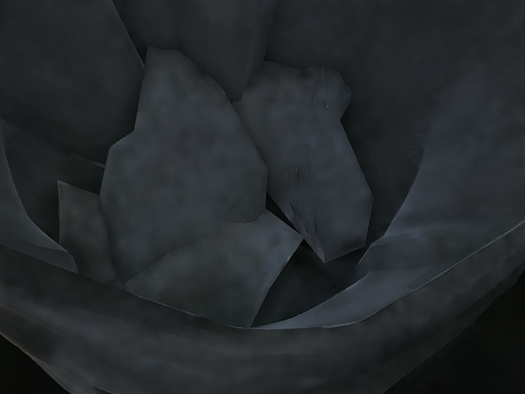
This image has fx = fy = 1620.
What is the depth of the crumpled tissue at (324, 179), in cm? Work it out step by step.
True size ≈ 9.1 cm
Edge pixels: (277, 63), (353, 250)
Size in the image = √((353 - 277)² + (250 - 63)²) = 202 px
Distance from the camera = focal length × true size / size in the image = 1620 × 9.1 / 202 = 73.0 cm
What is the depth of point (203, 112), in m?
0.698
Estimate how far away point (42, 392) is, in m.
0.818
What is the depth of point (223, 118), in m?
0.703
